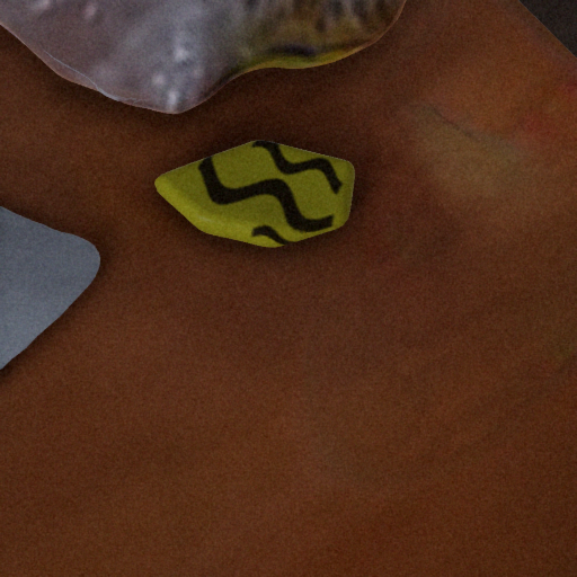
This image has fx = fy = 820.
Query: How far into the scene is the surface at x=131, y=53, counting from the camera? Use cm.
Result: It's about 31.2 cm away.
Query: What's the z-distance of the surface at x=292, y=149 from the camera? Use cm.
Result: I'd say 31.6 cm.
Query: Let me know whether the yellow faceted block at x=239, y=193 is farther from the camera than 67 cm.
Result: Nope.
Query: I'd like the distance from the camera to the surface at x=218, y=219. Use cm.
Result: I'd say 29.9 cm.
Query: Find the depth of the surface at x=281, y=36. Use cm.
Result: About 31.9 cm.
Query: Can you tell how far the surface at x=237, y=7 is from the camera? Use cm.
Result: Maybe 31.2 cm.
